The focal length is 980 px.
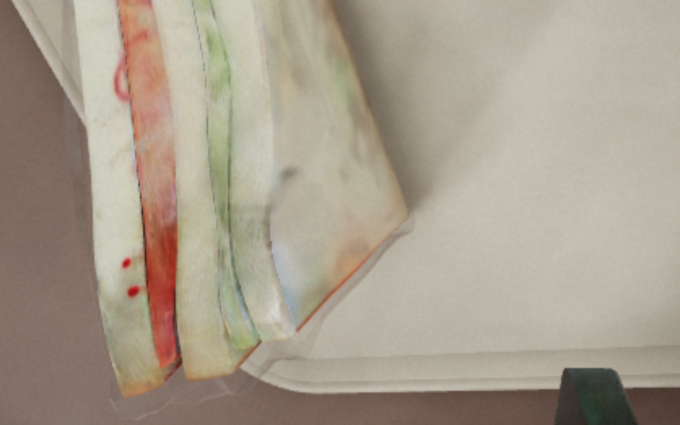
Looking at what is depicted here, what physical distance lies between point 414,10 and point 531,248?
0.083m

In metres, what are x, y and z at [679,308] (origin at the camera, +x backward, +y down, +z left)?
(-0.293, 0.029, -0.101)

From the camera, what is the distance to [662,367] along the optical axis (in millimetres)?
300

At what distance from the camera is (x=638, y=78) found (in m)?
0.252

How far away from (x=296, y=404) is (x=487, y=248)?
12.4 cm

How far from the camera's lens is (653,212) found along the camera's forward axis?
0.903 feet

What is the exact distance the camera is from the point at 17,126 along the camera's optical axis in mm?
338

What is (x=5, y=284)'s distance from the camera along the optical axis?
0.397 metres

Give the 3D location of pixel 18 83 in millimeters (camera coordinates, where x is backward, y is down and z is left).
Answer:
(-326, -43, 108)

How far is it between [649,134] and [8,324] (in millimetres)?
281

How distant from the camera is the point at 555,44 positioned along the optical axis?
253 mm

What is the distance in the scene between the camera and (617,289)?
0.296 metres

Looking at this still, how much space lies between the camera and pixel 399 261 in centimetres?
31.6
